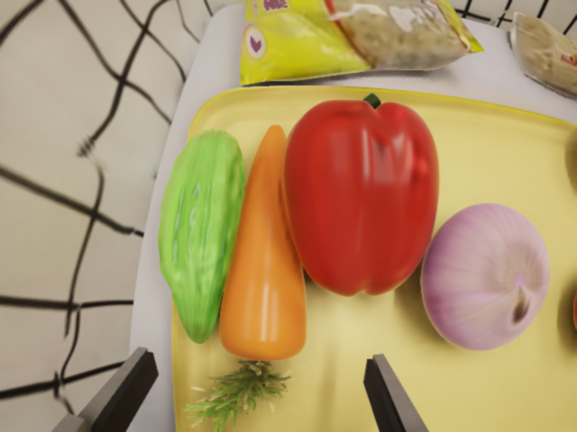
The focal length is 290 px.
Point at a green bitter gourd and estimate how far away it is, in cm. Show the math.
Pixel: (214, 175)
Opposite edges: (159, 227), (235, 241)
Apparent size = sqrt((235 - 159)**2 + (241 - 227)**2) = 77 px
True size ~ 4.2 cm
Distance from the camera = focal length * true size / apparent size = 290 * 4.2 / 77 = 15.8 cm
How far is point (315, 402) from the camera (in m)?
0.155
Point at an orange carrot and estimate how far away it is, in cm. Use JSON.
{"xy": [269, 320], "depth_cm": 13.0}
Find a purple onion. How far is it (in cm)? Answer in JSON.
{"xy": [471, 258], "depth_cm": 11.2}
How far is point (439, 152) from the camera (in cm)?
19.1
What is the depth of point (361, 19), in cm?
17.8
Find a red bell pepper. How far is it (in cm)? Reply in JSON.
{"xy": [335, 185], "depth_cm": 11.1}
